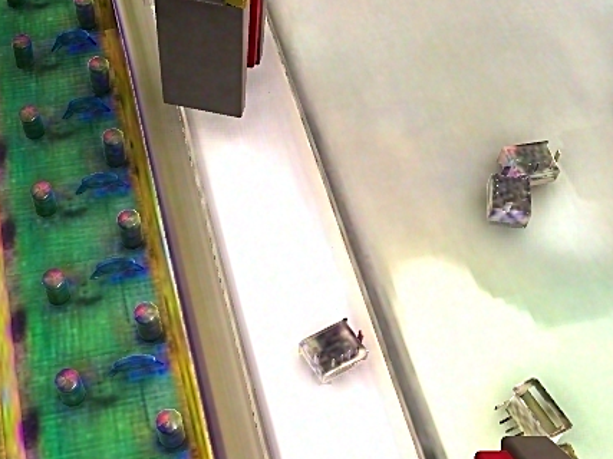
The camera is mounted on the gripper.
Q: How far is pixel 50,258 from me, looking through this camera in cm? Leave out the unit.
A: 26
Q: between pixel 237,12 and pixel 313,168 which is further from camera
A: pixel 313,168
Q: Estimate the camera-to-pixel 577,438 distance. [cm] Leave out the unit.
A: 23
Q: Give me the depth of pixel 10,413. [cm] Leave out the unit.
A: 23
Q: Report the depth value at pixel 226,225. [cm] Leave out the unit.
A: 26
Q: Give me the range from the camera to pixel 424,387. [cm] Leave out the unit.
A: 24
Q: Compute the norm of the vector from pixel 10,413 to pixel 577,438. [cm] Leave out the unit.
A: 14
